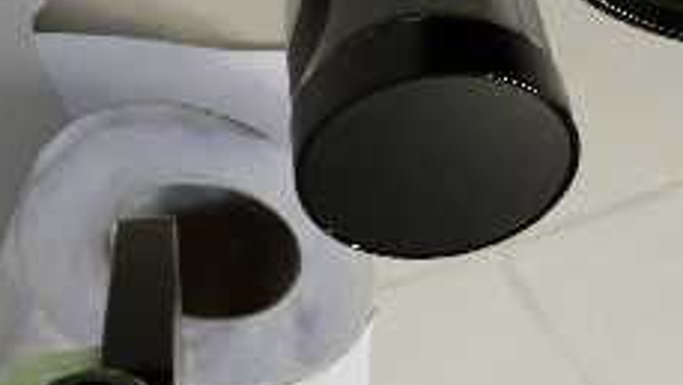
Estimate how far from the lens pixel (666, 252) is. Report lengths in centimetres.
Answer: The camera is 38.2 centimetres from pixel (666, 252).
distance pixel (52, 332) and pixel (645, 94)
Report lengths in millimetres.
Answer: Estimated: 158 millimetres.
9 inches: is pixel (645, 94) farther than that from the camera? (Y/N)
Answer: Y
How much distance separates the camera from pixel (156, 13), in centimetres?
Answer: The depth is 29.8 centimetres.
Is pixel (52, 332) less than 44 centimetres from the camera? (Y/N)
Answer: Y
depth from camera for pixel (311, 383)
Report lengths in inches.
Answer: Around 11.4 inches.
